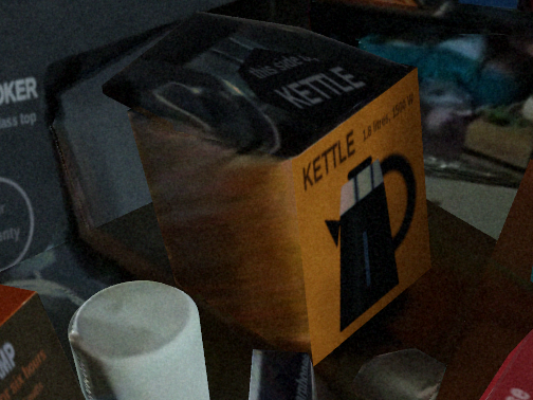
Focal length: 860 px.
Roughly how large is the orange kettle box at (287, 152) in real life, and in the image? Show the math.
Actual size ≈ 29.9 cm
Edge pixels: (236, 17), (355, 331)
Size in the image = √((355 - 236)² + (331 - 17)²) = 336 px
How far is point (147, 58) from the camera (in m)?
0.73
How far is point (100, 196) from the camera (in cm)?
86.1
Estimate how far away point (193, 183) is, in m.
0.67
